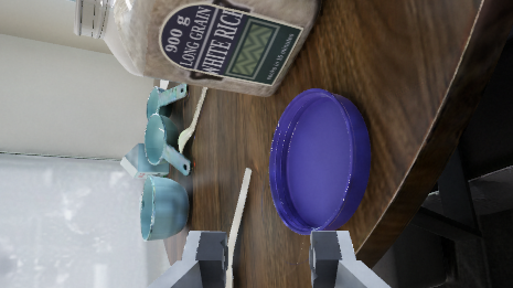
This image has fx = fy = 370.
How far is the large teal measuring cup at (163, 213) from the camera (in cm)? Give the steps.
Physical size ≈ 8.4 cm
Edge pixels: (163, 177), (163, 239)
Size in pixels = 239 − 177 = 62 px
Depth = focal length × physical size ÷ size in pixels = 370 × 8.4 ÷ 62 = 50.1 cm
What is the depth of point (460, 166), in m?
0.628
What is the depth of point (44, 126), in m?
1.676
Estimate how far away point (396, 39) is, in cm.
19.7
